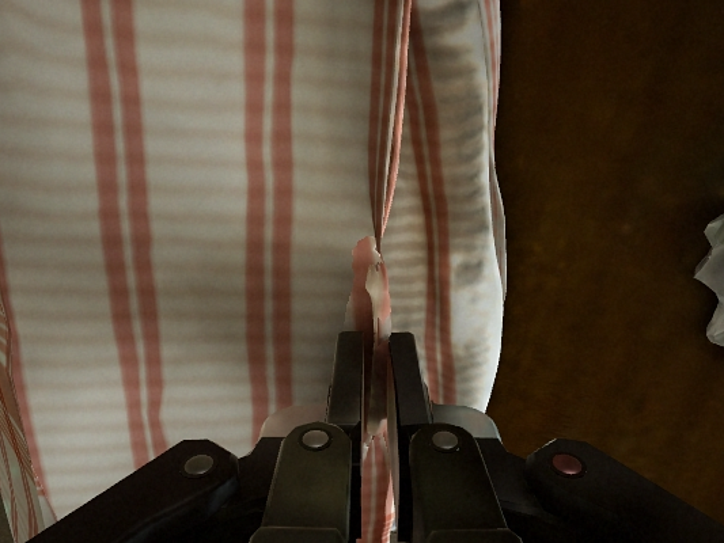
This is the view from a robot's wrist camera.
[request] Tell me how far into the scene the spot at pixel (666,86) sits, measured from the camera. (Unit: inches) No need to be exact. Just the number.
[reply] 7
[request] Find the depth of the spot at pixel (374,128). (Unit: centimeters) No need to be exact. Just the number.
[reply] 12
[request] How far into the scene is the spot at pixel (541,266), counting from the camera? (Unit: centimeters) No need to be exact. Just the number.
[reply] 19
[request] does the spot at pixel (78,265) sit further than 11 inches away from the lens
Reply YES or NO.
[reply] NO
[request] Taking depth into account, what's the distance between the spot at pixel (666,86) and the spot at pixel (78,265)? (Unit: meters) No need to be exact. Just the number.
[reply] 0.18
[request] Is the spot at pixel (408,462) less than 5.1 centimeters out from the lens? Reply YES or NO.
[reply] NO
